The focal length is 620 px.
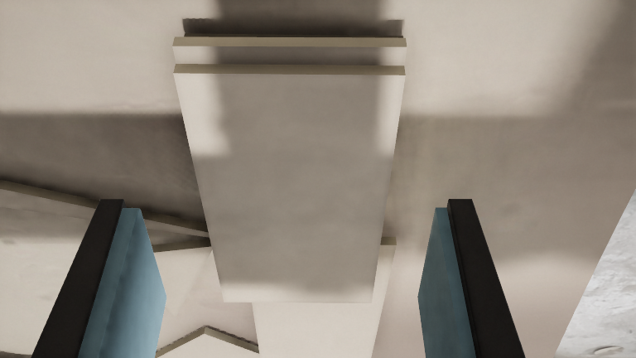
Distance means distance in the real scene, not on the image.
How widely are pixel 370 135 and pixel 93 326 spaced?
0.176ft

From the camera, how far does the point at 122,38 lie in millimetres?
104

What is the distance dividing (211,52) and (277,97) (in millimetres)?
12

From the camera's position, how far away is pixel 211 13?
10.0cm

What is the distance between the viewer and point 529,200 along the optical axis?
0.141 m

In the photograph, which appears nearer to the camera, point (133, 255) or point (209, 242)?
point (133, 255)

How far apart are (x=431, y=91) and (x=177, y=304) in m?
0.101

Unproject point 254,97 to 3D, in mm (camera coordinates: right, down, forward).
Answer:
(-10, -13, 100)

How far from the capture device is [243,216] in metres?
0.124

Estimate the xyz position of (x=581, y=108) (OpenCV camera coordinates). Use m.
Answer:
(0.050, -0.013, 0.117)

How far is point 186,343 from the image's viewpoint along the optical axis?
0.198 meters

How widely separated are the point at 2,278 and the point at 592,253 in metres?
0.158

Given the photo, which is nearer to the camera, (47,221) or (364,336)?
(47,221)

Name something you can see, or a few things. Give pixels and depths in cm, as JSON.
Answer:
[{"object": "off-white rectangular board", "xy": [191, 52], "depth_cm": 9.6}]

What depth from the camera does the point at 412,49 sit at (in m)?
0.106

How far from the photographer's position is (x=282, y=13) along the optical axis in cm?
10.0

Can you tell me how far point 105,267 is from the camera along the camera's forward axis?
0.331 feet

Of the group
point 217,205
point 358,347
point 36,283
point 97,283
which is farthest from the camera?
point 358,347
